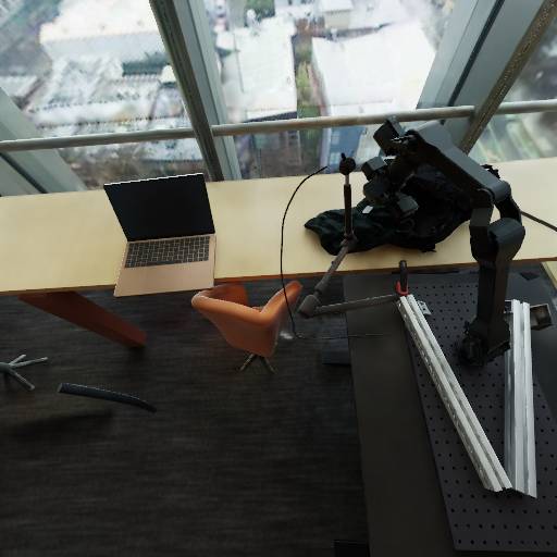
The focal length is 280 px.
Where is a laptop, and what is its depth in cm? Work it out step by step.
Pixel: (169, 210)
Opposite edges: (156, 178), (168, 293)
Apparent size = sqrt((168 - 156)**2 + (293 - 178)**2) = 116 px
True size ~ 37.2 cm
Depth = focal length * true size / apparent size = 280 * 37.2 / 116 = 89.8 cm
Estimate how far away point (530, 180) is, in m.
1.056
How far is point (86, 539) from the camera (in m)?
1.206
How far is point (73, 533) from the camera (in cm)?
121.7
